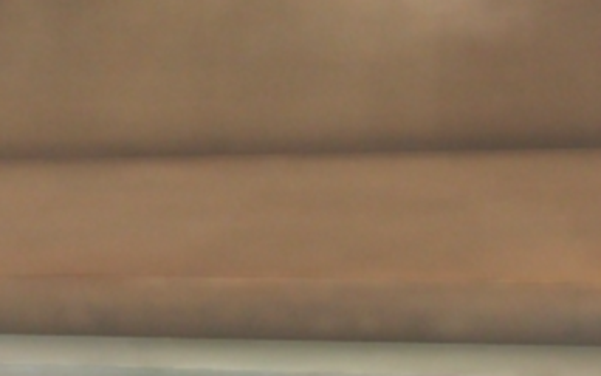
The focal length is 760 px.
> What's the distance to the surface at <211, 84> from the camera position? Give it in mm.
215 mm
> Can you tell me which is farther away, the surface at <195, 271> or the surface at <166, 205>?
The surface at <166, 205>
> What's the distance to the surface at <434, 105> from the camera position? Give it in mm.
203 mm
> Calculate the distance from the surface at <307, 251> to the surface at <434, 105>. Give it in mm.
88 mm
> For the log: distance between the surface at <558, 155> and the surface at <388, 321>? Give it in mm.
97 mm
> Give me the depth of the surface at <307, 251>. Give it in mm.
129 mm
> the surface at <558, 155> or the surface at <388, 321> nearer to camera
The surface at <388, 321>
